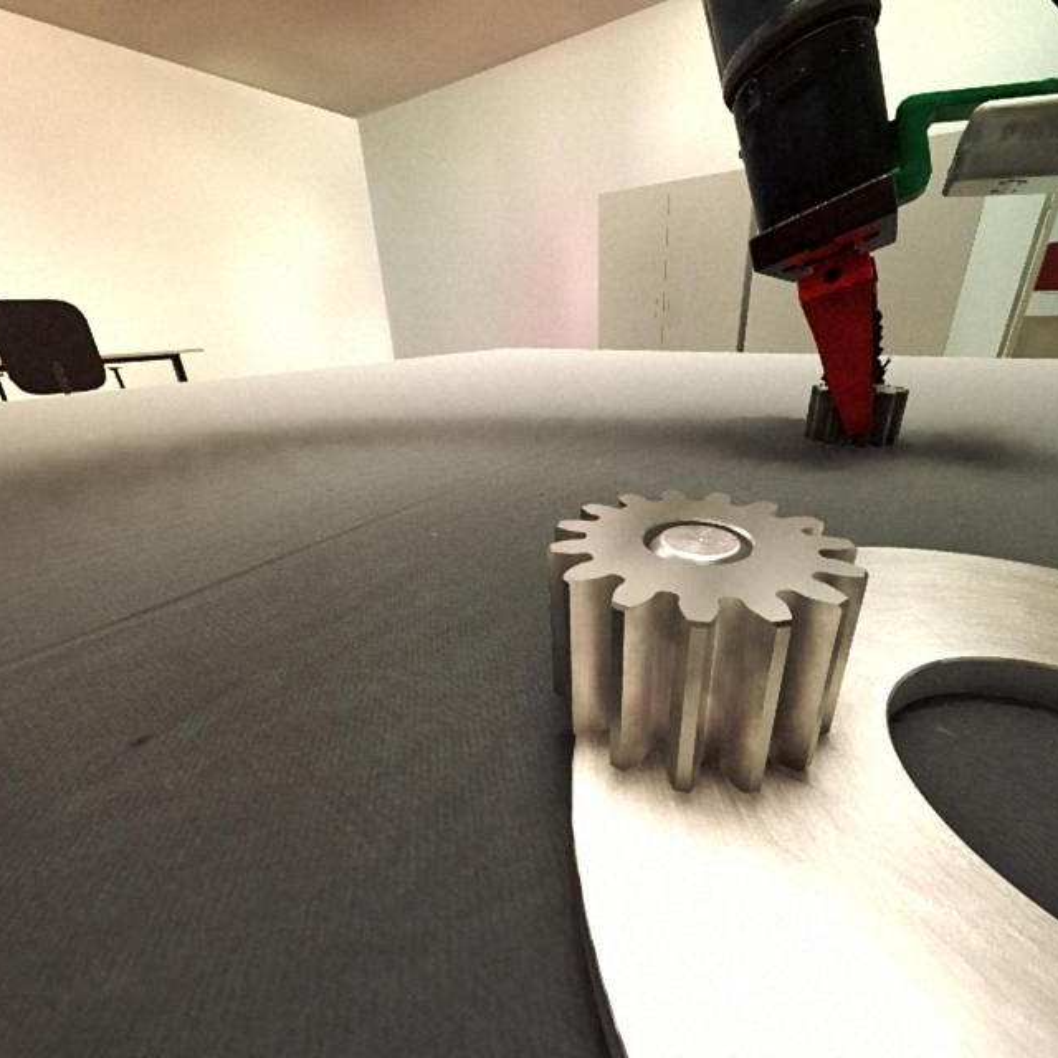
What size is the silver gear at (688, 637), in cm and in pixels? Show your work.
Physical size ~ 4.1 cm
Opposite edges: (549, 603), (843, 676)
Apparent size = sqrt((843 - 549)**2 + (676 - 603)**2) = 303 px
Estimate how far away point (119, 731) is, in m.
0.084
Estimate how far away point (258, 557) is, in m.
0.145
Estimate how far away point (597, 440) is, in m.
0.266
